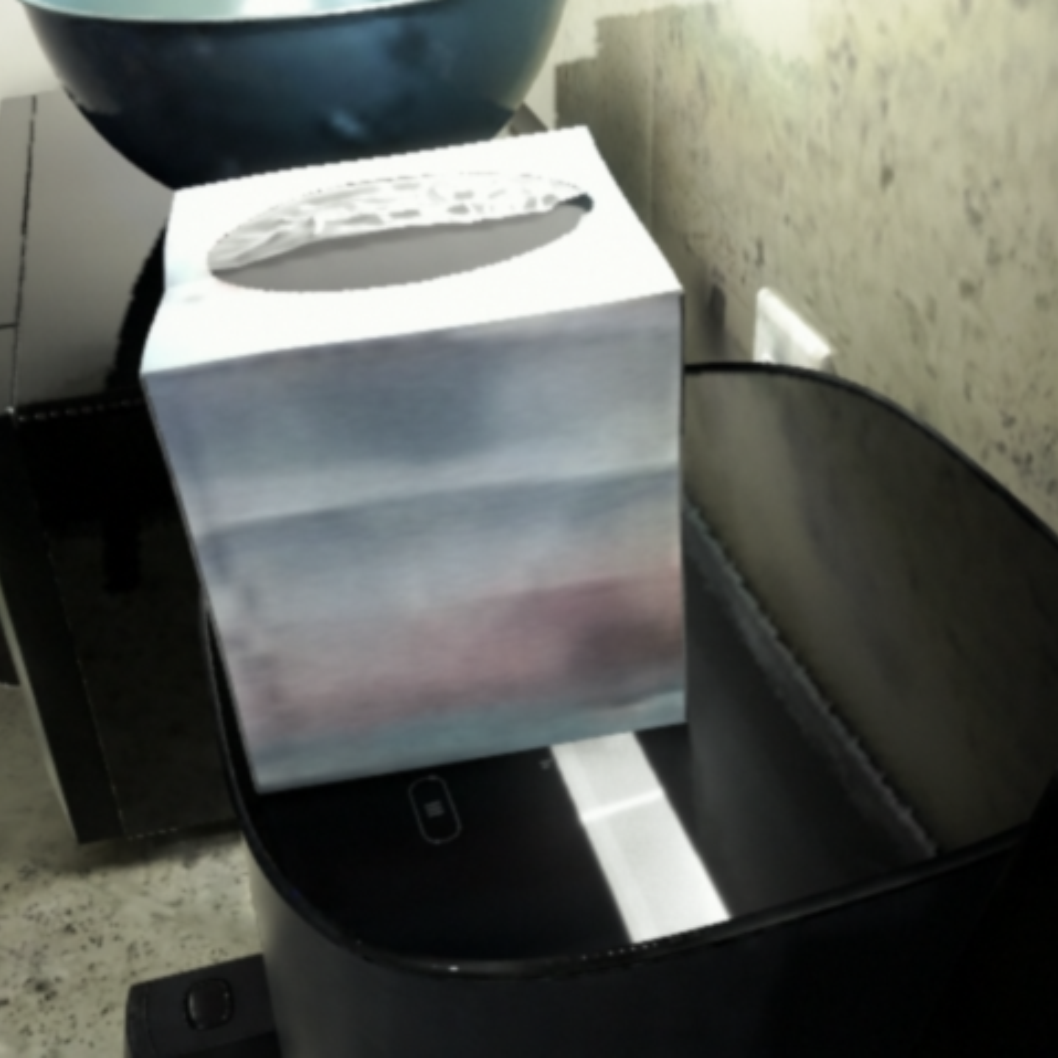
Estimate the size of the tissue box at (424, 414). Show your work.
Physical size ≈ 16.4 cm
Edges: (382, 157), (480, 757)
Size in pixels = sqrt((480 - 382)^2 + (757 - 157)^2) = 608 px
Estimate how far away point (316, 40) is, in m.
0.602
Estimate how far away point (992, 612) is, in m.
0.396
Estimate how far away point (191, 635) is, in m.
0.665
